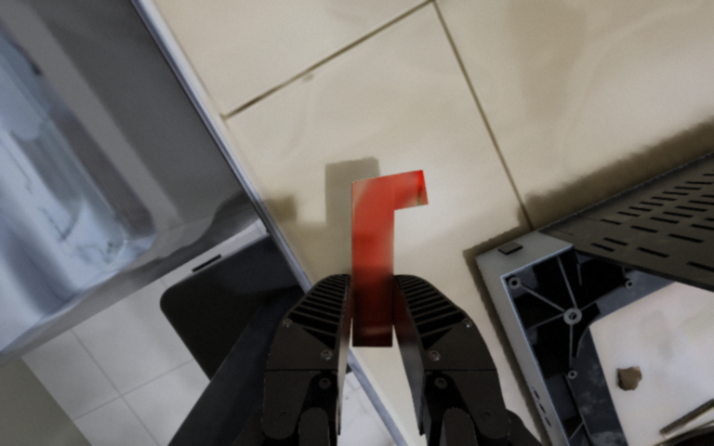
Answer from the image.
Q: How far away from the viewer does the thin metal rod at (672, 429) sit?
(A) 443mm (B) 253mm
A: (B) 253mm
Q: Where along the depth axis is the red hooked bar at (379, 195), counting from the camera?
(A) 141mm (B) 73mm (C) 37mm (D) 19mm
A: (A) 141mm
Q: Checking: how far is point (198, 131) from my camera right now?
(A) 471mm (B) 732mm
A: (A) 471mm
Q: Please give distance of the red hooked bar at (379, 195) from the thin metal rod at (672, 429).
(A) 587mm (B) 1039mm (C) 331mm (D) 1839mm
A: (C) 331mm
